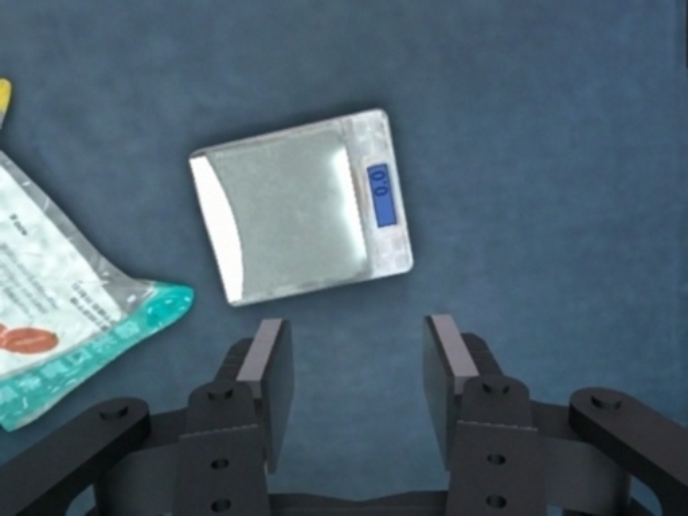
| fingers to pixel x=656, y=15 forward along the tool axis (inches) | 9 |
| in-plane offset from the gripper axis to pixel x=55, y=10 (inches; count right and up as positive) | [-7, 4] |
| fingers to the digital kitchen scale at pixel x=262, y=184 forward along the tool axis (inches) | 9 |
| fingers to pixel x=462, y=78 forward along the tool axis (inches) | 9 |
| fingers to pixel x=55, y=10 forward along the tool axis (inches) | 10 |
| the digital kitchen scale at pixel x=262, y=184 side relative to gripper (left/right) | left |
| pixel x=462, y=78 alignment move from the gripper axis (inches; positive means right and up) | [3, 3] |
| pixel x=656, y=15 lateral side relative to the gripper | right |
